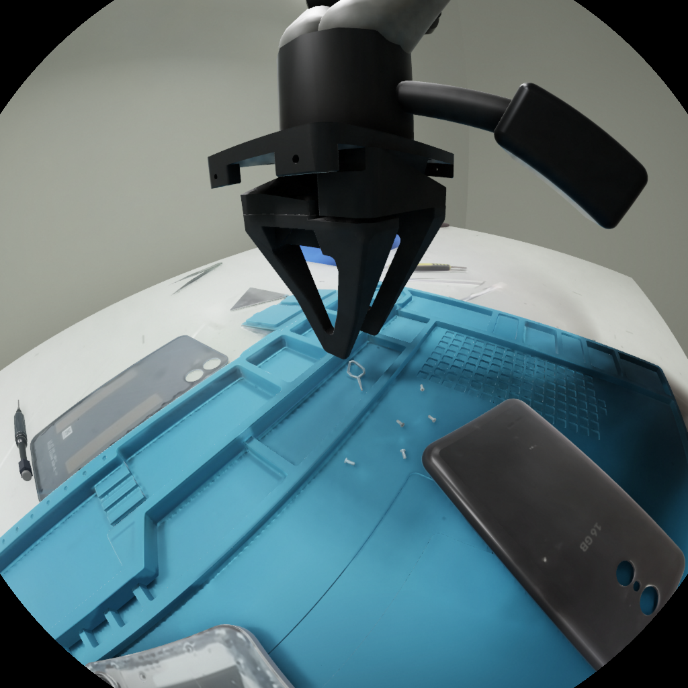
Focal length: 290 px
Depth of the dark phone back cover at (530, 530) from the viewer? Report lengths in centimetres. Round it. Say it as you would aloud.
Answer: seven centimetres
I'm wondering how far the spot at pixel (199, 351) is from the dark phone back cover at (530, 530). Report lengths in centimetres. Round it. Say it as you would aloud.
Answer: twenty-three centimetres
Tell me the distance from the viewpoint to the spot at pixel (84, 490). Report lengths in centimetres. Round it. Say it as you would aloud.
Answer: eight centimetres
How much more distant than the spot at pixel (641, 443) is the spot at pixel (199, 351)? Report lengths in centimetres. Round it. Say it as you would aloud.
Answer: ten centimetres
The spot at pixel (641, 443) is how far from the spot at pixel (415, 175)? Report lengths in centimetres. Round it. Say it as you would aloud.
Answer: nineteen centimetres
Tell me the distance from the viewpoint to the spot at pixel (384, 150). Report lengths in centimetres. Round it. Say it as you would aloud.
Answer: seven centimetres
